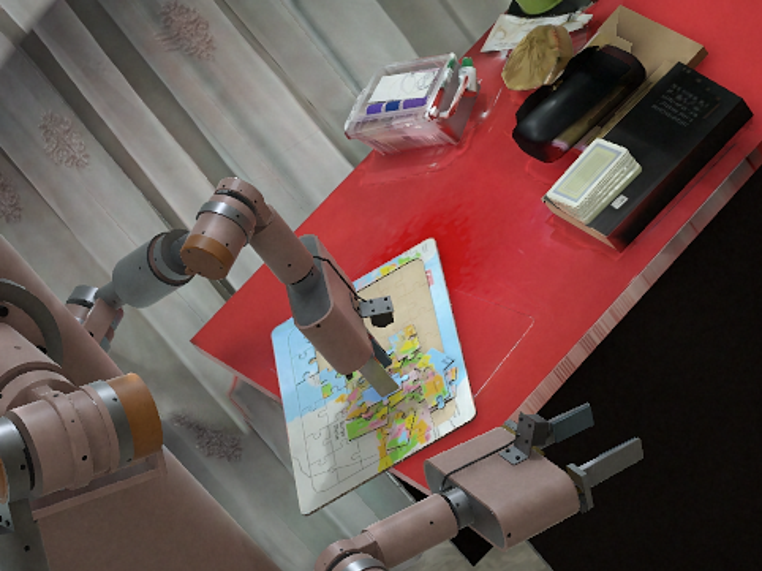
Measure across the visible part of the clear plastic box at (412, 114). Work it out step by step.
True span ≈ 11.2 cm
Opposite edges: (405, 60), (418, 150)
Span in pixels = √((418 - 405)² + (150 - 60)²) = 91 px
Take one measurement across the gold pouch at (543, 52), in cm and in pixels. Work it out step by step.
True span ≈ 9.7 cm
Opposite edges: (513, 89), (564, 27)
Span in pixels = √((564 - 513)² + (89 - 27)²) = 80 px
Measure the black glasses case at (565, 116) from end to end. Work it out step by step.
True span ≈ 16.2 cm
Opposite edges: (525, 153), (632, 55)
Span in pixels = √((632 - 525)² + (153 - 55)²) = 145 px
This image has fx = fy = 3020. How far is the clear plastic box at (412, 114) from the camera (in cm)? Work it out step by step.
Distance from the camera = focal length × true span / span in pixels = 3020 × 11.2 / 91 = 371.7 cm
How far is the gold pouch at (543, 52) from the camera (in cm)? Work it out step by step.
Distance from the camera = focal length × true span / span in pixels = 3020 × 9.7 / 80 = 366.2 cm
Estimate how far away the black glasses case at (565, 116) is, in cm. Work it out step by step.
Distance from the camera = focal length × true span / span in pixels = 3020 × 16.2 / 145 = 337.4 cm
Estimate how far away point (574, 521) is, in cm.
331.1
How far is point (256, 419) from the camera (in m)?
3.719
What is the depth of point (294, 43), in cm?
354.7
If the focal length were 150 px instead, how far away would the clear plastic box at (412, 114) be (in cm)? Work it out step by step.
Distance from the camera = focal length × true span / span in pixels = 150 × 11.2 / 91 = 18.5 cm
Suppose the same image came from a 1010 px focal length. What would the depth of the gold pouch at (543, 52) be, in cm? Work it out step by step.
Distance from the camera = focal length × true span / span in pixels = 1010 × 9.7 / 80 = 122.5 cm
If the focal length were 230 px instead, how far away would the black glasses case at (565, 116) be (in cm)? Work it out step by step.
Distance from the camera = focal length × true span / span in pixels = 230 × 16.2 / 145 = 25.7 cm
